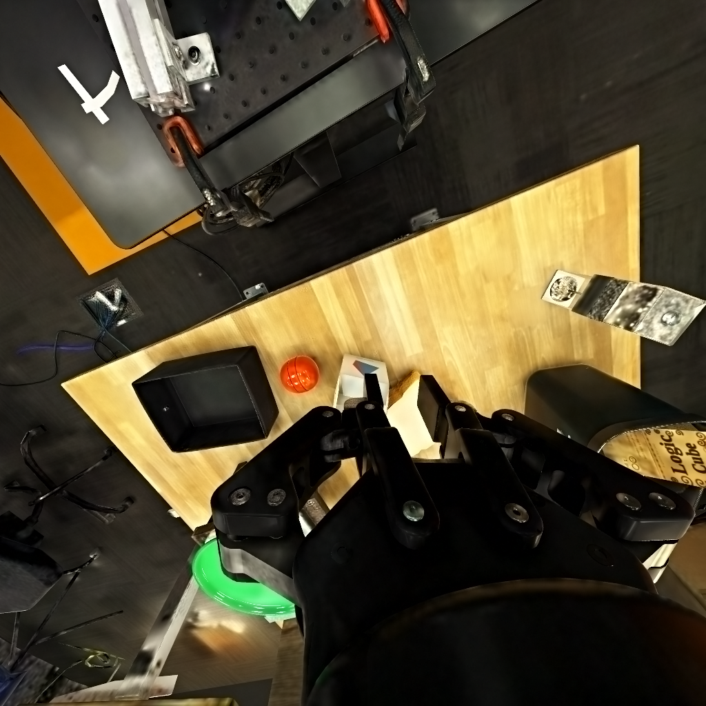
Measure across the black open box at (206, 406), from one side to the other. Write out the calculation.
Physical size ≈ 15.0 cm
Edge pixels: (197, 355), (214, 447)
Size in the image = √((214 - 197)² + (447 - 355)²) = 94 px
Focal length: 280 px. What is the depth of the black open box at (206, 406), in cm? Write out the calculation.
Distance from the camera = focal length × physical size / size in the image = 280 × 15.0 / 94 = 44.7 cm
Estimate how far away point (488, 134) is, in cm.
91.2
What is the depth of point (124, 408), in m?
0.50
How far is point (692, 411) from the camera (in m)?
1.30
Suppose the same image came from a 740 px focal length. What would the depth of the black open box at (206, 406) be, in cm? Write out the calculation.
Distance from the camera = focal length × physical size / size in the image = 740 × 15.0 / 94 = 118.1 cm
